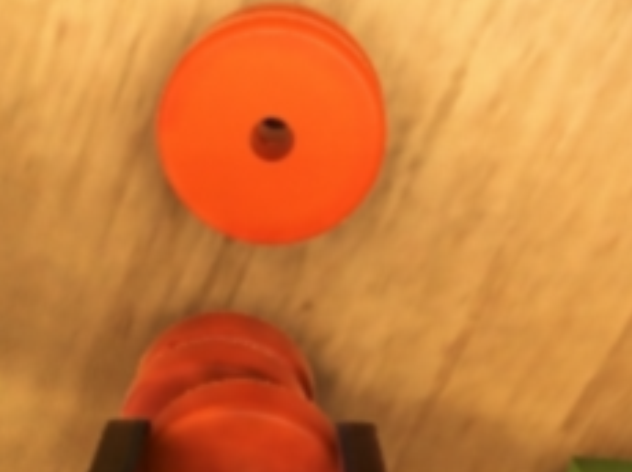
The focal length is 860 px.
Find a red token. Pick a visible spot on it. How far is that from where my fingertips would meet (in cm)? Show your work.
Where the fingertips would meet: pixel (242, 461), depth ≈ 15.2 cm
Red token: pixel (215, 177), depth ≈ 14.0 cm
Forward = object depth - fingertip depth = 14.0 - 15.2 = -1.2 cm
Right of the fingertips ≈ -0.4 cm
Down from the fingertips ≈ -4.8 cm
Straight-line distance = √(forward² + right² + down²) = √((-1.2)² + (-0.4)² + (-4.8)²) = 5.0 cm
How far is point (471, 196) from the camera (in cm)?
16.3
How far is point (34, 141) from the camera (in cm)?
15.8
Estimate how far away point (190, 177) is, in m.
0.140
